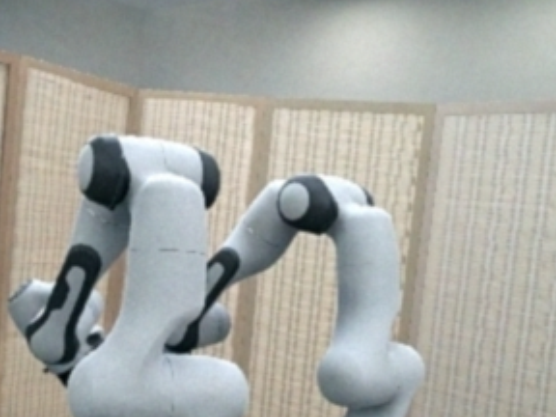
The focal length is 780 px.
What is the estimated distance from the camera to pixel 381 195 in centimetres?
236.8

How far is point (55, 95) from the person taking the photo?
2244 mm

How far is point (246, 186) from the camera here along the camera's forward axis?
2.49m

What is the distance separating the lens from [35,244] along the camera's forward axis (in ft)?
7.27

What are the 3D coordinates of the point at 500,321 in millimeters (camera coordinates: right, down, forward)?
(584, 303, 2140)

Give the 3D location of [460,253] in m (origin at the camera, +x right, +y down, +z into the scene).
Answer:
(0.498, 0.130, 2.239)

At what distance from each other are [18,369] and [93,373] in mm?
1361

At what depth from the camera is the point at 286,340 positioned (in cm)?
243.2

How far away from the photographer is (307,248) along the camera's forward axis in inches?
95.52

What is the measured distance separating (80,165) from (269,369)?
148.6 centimetres

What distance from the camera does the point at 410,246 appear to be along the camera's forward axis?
2333 mm

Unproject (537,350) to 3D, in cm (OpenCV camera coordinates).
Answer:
(65.5, 36.6, 206.7)

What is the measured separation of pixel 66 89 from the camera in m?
2.29

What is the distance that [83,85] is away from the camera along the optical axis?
2.35 metres

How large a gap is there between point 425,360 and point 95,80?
1.29 meters
